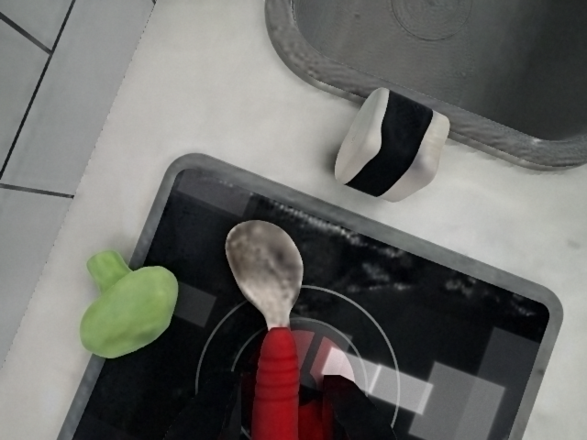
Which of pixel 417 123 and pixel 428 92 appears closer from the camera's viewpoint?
pixel 417 123

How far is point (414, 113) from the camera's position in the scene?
10.2 centimetres

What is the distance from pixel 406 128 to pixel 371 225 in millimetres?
46

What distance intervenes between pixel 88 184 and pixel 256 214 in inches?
3.16

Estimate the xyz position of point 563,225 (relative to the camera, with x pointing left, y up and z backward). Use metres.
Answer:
(-0.128, -0.002, -0.137)

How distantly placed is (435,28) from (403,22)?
24 mm

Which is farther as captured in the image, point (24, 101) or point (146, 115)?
point (146, 115)

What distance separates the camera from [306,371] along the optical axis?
12.9 centimetres

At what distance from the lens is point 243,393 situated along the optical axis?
12.8cm

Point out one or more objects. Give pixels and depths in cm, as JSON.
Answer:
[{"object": "green toy broccoli", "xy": [146, 294], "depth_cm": 10.5}, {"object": "toy sushi roll", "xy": [402, 151], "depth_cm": 10.1}, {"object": "spoon", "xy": [271, 269], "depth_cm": 13.0}]

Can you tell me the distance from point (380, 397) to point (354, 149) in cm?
10.9

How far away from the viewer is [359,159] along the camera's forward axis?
0.105 meters

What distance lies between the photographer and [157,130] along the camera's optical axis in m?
0.136

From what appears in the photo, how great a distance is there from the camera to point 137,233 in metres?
0.134

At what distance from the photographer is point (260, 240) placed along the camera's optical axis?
12.7 centimetres

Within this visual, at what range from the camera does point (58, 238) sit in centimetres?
13.4

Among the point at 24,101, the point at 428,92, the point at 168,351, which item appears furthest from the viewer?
the point at 428,92

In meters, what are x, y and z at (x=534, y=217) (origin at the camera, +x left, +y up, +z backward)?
(-0.114, 0.001, -0.137)
